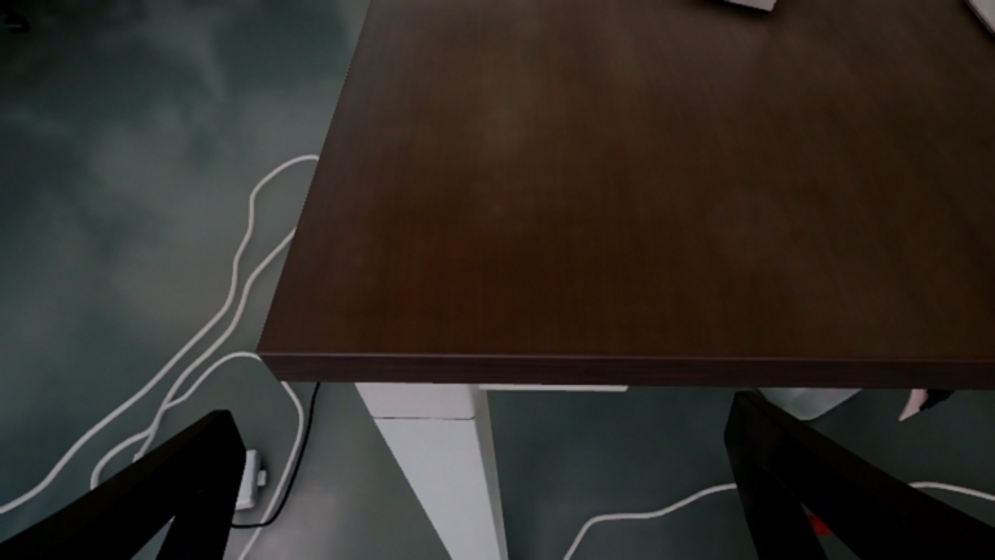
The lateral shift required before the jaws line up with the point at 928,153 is 20 centimeters right.
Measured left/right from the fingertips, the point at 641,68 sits 8 centimeters right.
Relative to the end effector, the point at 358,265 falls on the left.
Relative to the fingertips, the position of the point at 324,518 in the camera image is lower.
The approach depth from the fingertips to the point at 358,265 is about 11 centimeters.
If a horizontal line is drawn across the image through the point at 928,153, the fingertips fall below it.
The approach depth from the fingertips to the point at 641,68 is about 22 centimeters.
